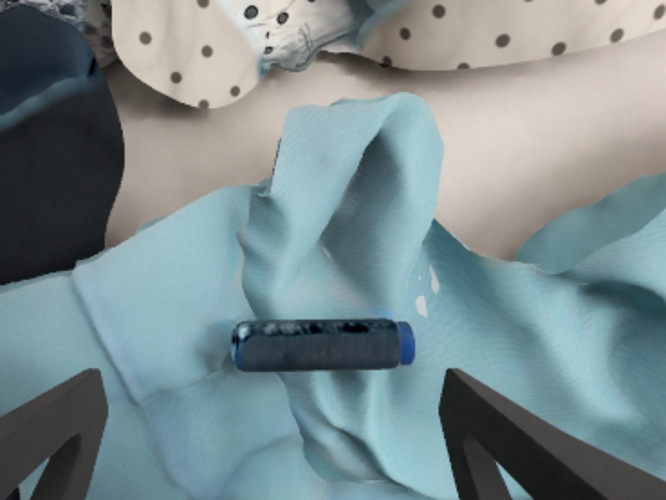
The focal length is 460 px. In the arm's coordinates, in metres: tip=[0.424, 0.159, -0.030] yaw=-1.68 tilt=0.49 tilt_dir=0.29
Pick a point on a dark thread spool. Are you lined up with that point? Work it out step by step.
Dark thread spool: pixel (383, 336)
Where the gripper would land: (300, 353)
Error right in the picture ≈ 0.027 m
Error up in the picture ≈ 0.005 m
Picture right, in the arm's axes = (cos(yaw), sin(yaw)) = (cos(-1.68), sin(-1.68)) = (-0.109, -0.994)
Picture up, in the arm's axes = (-sin(yaw), cos(yaw)) = (0.994, -0.109)
Move = error right * picture right + error up * picture up = 0.027 * (-0.109, -0.994) + 0.005 * (0.994, -0.109) = (0.002, -0.027) m
New position = tip + move = (0.424, 0.159) + (0.002, -0.027) = (0.426, 0.132) m
Distance to move = sqrt(0.002^2 + (-0.027)^2) = 0.027 m
Lined up (within 0.02 m)? 0.027 >= 0.02, so no
